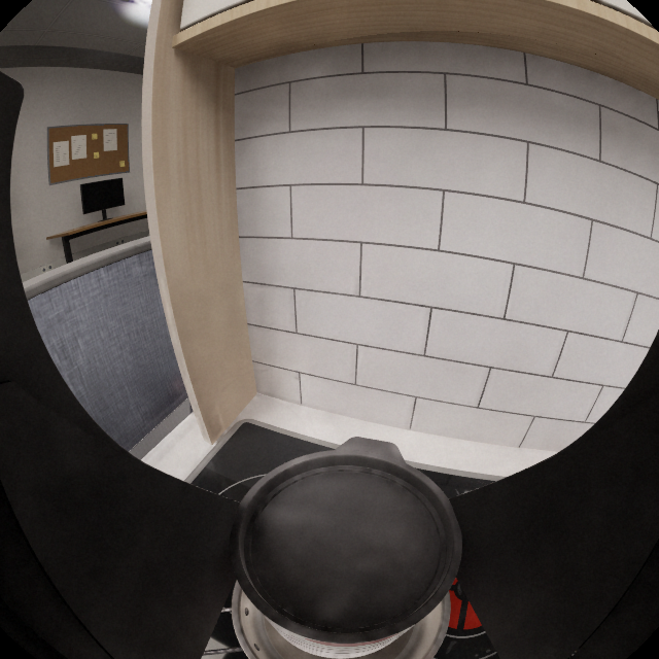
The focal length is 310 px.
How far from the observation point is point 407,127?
14.8 centimetres

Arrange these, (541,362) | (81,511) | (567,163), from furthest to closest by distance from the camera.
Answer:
(541,362)
(567,163)
(81,511)

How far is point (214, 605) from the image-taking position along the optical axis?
0.160 ft

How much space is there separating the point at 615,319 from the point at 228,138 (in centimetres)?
29.6

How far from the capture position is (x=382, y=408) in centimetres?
24.1

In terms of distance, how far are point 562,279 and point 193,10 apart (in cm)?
27.5

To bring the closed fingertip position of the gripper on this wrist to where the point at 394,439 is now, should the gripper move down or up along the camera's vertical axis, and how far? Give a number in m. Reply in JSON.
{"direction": "down", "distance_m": 0.026}

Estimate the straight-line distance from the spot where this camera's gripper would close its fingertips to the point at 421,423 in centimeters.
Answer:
16.4

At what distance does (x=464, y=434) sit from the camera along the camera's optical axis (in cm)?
22.4

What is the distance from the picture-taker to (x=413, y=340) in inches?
8.12

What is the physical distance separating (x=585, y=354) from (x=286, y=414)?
24.5 centimetres

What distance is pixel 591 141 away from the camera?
107mm

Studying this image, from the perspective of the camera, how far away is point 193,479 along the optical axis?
0.186 m

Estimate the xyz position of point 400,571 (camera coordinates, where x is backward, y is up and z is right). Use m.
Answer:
(-0.062, -0.064, 0.019)

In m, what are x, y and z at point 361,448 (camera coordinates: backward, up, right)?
(-0.098, -0.041, 0.011)

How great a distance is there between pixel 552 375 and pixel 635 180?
147 mm

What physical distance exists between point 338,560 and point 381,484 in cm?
3.1

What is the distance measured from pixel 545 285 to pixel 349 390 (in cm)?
16.6

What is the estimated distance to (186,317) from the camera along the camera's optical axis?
7.21 inches

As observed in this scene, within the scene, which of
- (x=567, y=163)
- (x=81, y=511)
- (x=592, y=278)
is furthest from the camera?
(x=592, y=278)

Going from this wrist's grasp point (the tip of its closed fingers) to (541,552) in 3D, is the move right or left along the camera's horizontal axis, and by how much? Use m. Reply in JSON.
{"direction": "right", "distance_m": 0.034}

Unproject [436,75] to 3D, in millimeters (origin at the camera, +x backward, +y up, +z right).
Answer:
(-127, 147, 62)

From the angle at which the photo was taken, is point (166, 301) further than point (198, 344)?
No

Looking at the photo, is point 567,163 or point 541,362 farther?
point 541,362

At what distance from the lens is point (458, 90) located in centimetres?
12.6

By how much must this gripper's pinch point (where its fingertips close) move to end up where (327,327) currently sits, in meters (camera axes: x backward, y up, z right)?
(-0.139, 0.064, -0.005)

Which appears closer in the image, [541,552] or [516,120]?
[541,552]
